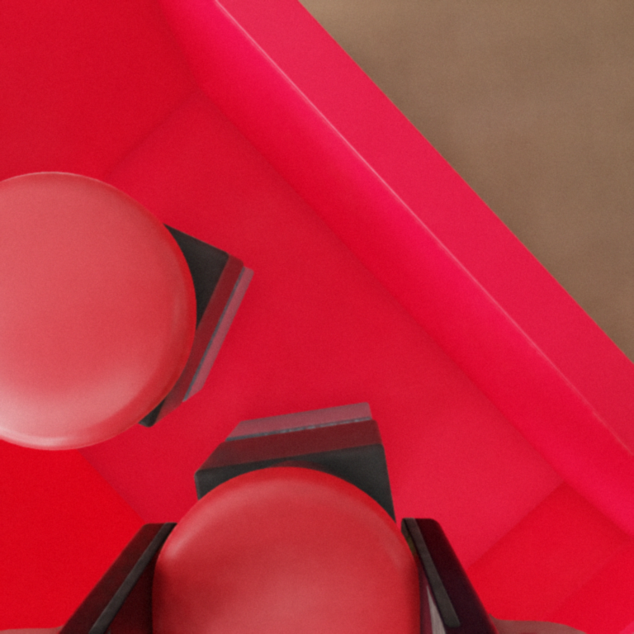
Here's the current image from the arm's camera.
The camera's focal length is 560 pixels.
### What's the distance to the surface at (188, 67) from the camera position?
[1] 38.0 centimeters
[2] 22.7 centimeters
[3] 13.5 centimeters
3

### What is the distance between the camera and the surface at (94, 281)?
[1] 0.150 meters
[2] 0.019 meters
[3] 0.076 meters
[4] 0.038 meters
3

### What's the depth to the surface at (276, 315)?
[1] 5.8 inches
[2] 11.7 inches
1

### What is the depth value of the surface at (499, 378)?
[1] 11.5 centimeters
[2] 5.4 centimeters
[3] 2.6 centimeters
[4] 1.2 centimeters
1

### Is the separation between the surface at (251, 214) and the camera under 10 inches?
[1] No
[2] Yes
2

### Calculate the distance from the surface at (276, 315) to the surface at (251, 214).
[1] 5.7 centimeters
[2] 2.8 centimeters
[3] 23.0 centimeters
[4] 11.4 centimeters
2

